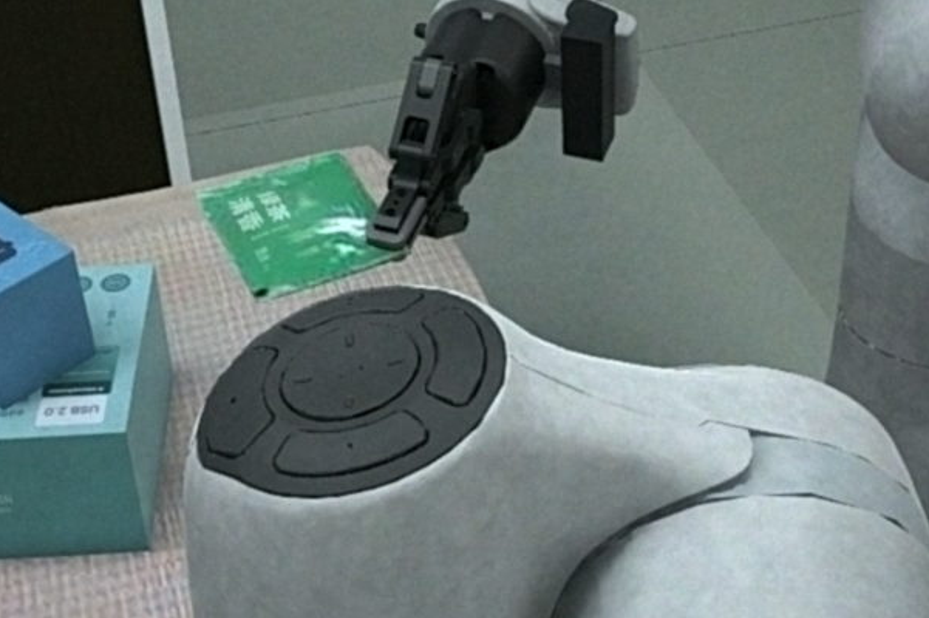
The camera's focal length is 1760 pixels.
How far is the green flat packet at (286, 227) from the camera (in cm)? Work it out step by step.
True span ≈ 8.8 cm
Edges: (225, 247), (373, 201)
Span in pixels = √((373 - 225)² + (247 - 201)²) = 155 px
Depth = focal length · true span / span in pixels = 1760 · 8.8 / 155 = 99.9 cm
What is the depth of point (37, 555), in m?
1.059
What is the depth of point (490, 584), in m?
0.381
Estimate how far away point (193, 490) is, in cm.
39.0
